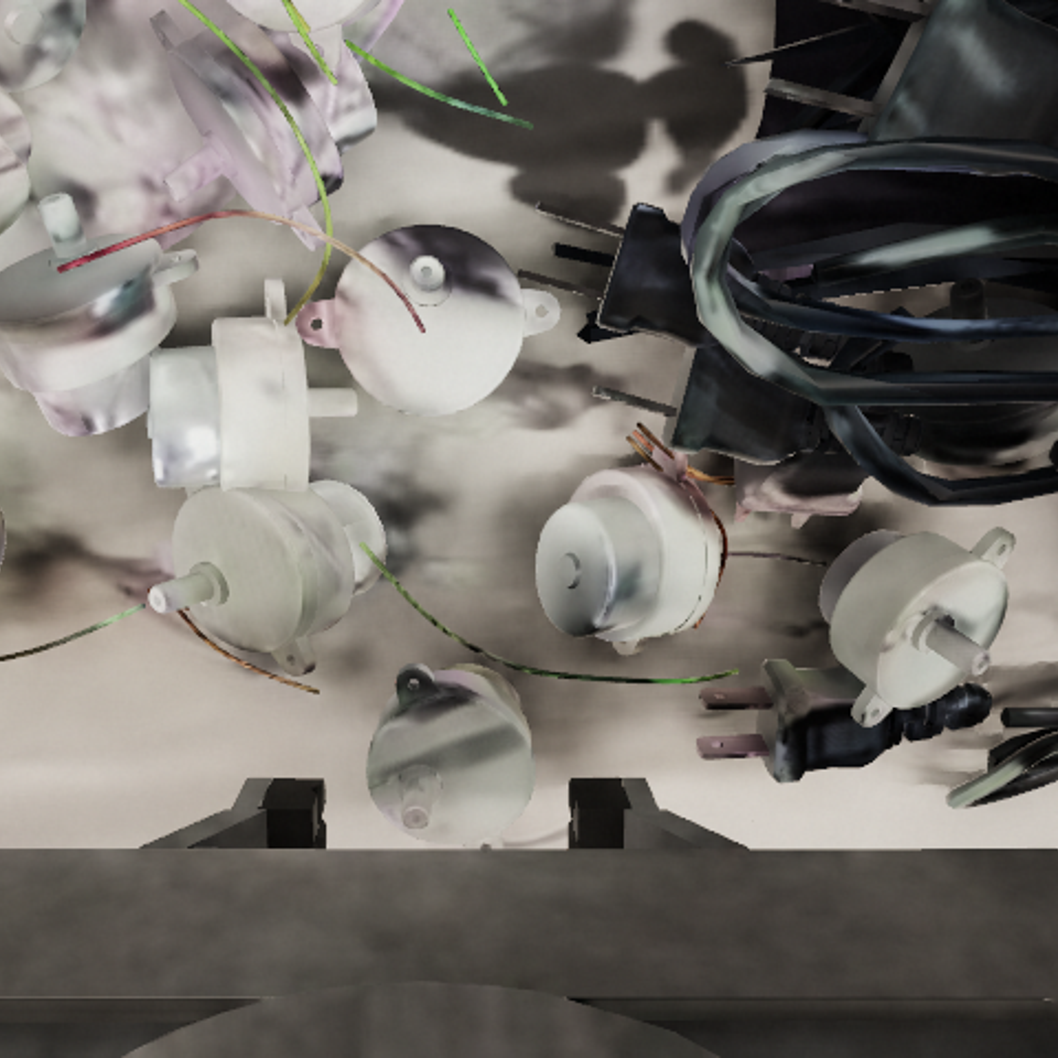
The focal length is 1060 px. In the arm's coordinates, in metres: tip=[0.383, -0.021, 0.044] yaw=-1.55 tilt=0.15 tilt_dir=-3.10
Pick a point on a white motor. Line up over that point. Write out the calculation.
White motor: pixel (446, 761)
Where the gripper would land: (447, 788)
Gap right in the picture: about 0.000 m
Gap up in the picture: about 0.006 m
Picture right, in the arm's axes = (cos(yaw), sin(yaw)) = (cos(-1.55), sin(-1.55)) = (0.021, -1.000)
Picture up, in the arm's axes = (-sin(yaw), cos(yaw)) = (1.000, 0.021)
Move = gap right * picture right + gap up * picture up = 0.000 * (0.021, -1.000) + 0.006 * (1.000, 0.021) = (0.006, 0.000) m
Goal = tip + move = (0.383, -0.021) + (0.006, 0.000) = (0.389, -0.021) m
Length of the move = sqrt(0.006^2 + 0.000^2) = 0.006 m
Already lined up (within 0.02 m)? 0.006 < 0.02, so yes
